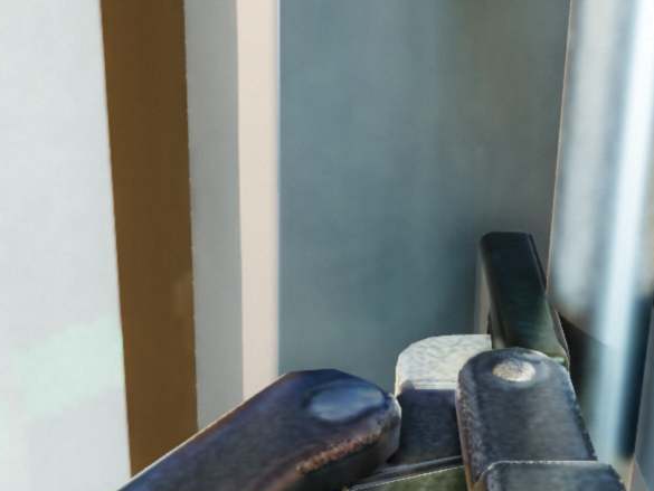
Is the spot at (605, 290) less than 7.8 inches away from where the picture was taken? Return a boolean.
true
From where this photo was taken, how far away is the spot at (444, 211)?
about 6.5 inches
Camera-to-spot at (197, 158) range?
about 6.4 inches
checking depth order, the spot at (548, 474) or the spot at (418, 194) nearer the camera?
the spot at (548, 474)
